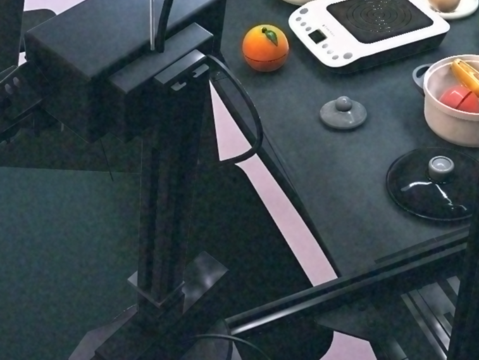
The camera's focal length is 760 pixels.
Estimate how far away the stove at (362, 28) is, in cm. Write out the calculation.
True size ≈ 18.8 cm
Endpoints: (302, 44), (432, 10)
Size in the image = sqrt((432 - 302)^2 + (44 - 10)^2) = 134 px
Distance = focal length * true size / size in the image = 760 * 18.8 / 134 = 106.6 cm
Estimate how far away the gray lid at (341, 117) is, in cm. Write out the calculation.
True size ≈ 3.9 cm
Endpoints: (336, 128), (350, 99)
Size in the image = sqrt((350 - 336)^2 + (128 - 99)^2) = 32 px
Distance = focal length * true size / size in the image = 760 * 3.9 / 32 = 92.6 cm
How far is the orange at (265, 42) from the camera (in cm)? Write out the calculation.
True size ≈ 5.7 cm
Endpoints: (242, 42), (287, 42)
Size in the image = 287 - 242 = 45 px
Distance = focal length * true size / size in the image = 760 * 5.7 / 45 = 96.3 cm
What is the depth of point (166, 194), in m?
0.409
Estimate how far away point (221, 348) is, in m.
0.572
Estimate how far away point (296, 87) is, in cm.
96.7
